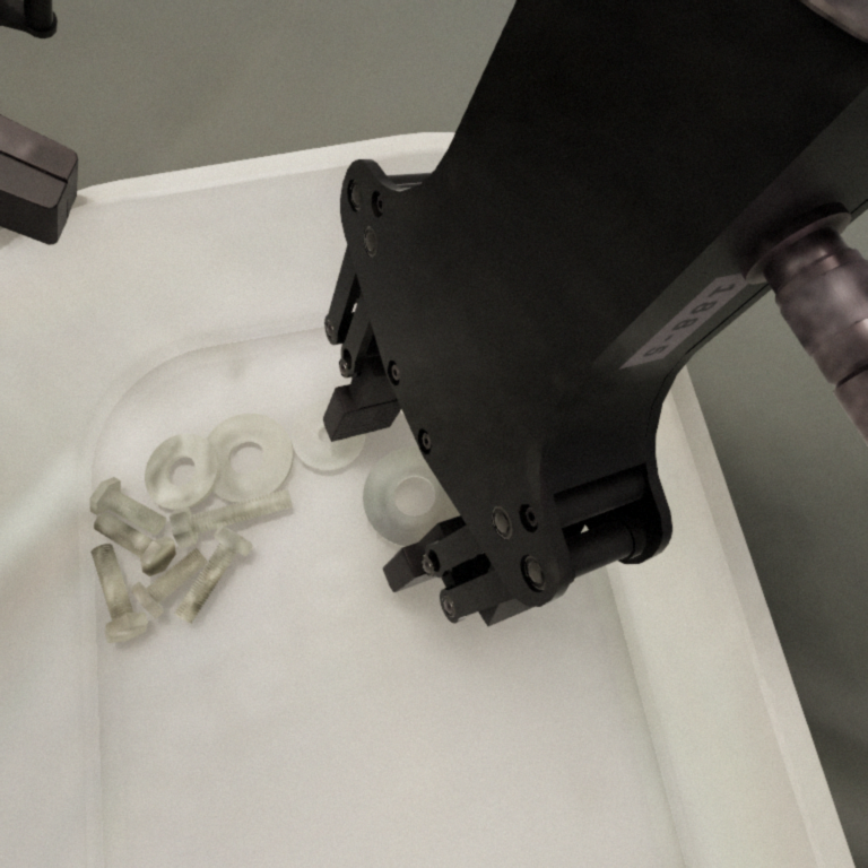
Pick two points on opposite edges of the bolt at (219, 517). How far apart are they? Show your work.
Physical size ~ 3.2 cm
Edges: (171, 531), (290, 497)
Size in pixels = sqrt((290 - 171)**2 + (531 - 497)**2) = 124 px
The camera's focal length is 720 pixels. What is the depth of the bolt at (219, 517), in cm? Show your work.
Distance from the camera = focal length * physical size / size in pixels = 720 * 3.2 / 124 = 18.6 cm
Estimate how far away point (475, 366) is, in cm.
11.7
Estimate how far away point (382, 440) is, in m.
0.209
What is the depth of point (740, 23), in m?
0.065
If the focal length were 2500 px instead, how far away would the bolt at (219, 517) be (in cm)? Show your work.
Distance from the camera = focal length * physical size / size in pixels = 2500 * 3.2 / 124 = 64.5 cm
